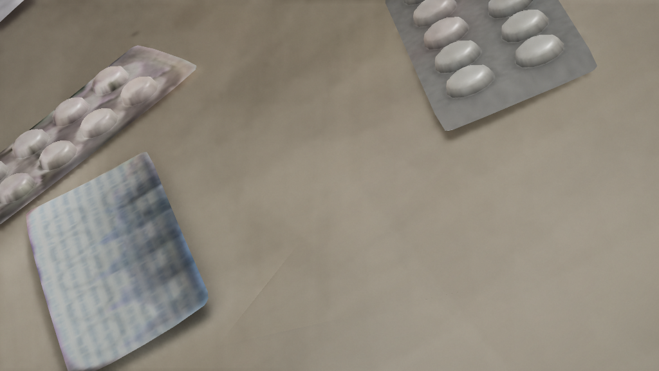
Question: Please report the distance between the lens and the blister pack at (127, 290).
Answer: 43.0 centimetres.

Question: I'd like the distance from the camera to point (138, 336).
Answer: 41.6 centimetres.

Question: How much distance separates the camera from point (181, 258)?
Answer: 43.0 centimetres.

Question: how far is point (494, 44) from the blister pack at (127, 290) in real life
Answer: 9.9 centimetres.

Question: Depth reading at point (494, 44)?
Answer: 45.3 centimetres.

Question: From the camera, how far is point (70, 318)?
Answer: 43.1 centimetres.

